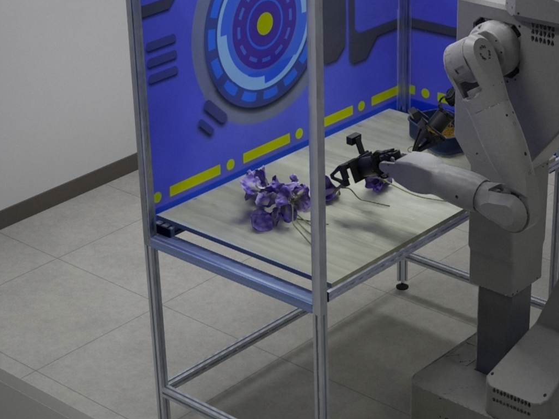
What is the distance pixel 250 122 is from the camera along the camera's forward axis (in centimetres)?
466.1

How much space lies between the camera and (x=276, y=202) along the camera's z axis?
4295mm

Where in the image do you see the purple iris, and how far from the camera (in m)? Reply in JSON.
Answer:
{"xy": [291, 214], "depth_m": 4.326}

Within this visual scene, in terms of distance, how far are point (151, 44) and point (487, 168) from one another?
1033 mm

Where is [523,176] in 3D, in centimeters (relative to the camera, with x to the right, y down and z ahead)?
(64.8, -8.8, 389.1)

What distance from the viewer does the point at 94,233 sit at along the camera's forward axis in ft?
19.778

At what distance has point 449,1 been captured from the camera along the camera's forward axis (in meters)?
4.937

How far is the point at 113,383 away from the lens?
4982 millimetres

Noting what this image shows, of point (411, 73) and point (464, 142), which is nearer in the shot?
point (464, 142)

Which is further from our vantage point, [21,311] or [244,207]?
[21,311]

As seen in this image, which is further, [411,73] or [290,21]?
[411,73]

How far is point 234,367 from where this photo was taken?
5049 millimetres

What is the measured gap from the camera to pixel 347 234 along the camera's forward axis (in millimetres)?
4292

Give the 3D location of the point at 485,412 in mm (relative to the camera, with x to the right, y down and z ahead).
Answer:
(607, 600, 4318)

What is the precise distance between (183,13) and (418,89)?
1.160 m

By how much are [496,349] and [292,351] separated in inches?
36.35

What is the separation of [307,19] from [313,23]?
0.021 metres

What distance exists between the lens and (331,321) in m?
5.314
